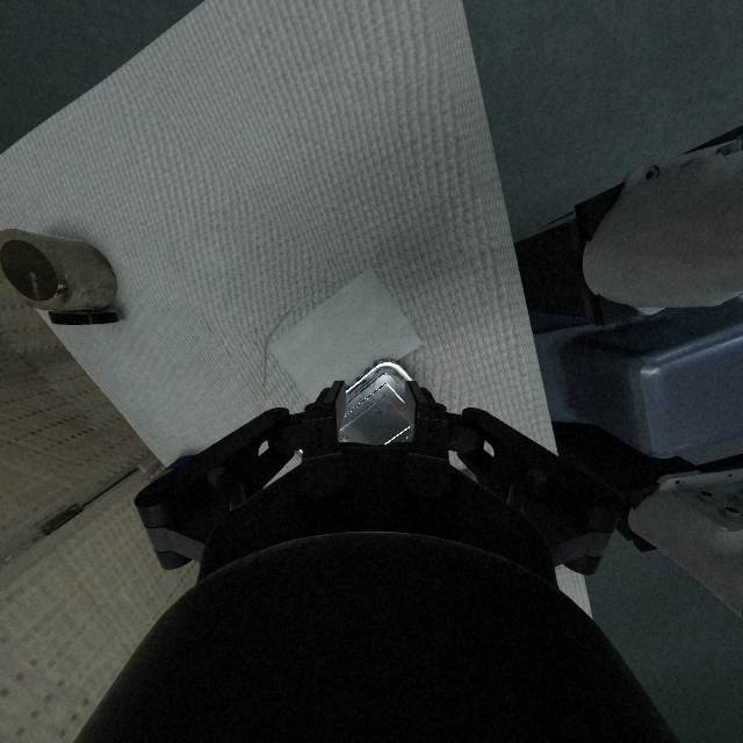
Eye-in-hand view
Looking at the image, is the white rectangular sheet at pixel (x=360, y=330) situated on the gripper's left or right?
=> Left for the white rectangular sheet at pixel (x=360, y=330).
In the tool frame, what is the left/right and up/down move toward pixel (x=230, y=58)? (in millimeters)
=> Move 175 mm left and 335 mm up.
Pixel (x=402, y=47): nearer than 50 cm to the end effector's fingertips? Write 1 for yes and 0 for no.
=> 1
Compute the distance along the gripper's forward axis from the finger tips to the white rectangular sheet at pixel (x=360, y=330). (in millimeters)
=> 230 mm in the pointing direction.
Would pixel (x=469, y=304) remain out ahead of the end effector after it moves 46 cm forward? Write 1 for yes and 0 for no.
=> 0
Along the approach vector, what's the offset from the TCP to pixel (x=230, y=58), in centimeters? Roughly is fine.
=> It's 24 cm.
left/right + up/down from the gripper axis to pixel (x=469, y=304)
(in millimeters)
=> Go 143 mm right and 52 mm up.
